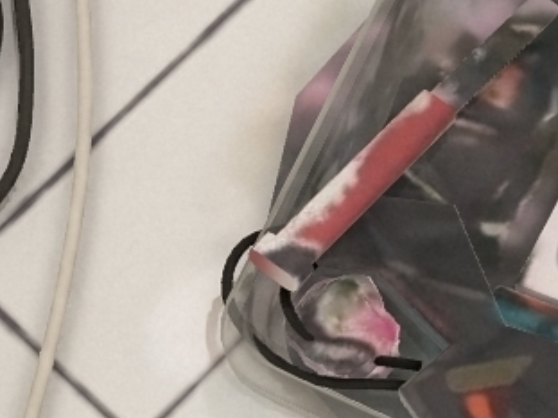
Prompt: depth of pixel (8, 15)
Measure in inches.
Response: around 43.8 in

Prompt: Along the viewing direction, how far away is pixel (508, 381)? Measure in inches.
Response: around 39.3 in

Prompt: Tell me how far into the scene pixel (485, 244) sits, measured from the camera. Measure in inches.
Response: around 40.8 in

Prompt: Range to pixel (79, 144)? Measure in inches.
Response: around 42.6 in

